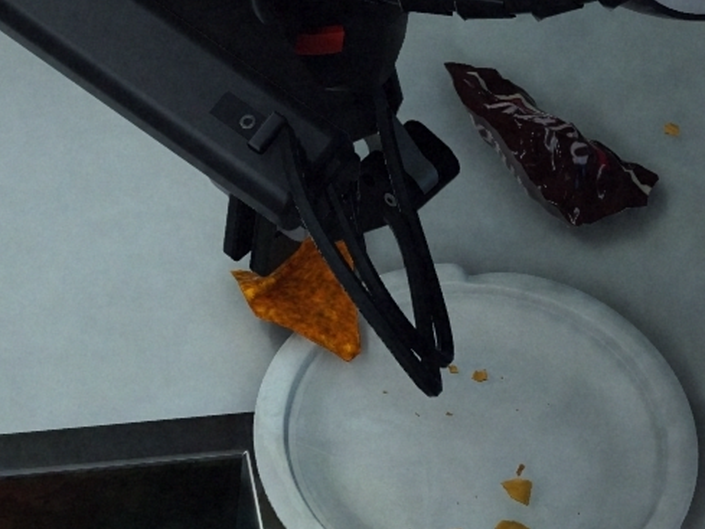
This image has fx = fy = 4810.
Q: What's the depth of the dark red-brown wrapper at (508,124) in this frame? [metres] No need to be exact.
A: 1.7
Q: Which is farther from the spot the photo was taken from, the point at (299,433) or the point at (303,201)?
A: point at (299,433)
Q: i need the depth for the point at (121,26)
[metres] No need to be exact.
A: 1.5
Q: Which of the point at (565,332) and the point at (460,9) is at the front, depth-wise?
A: point at (460,9)
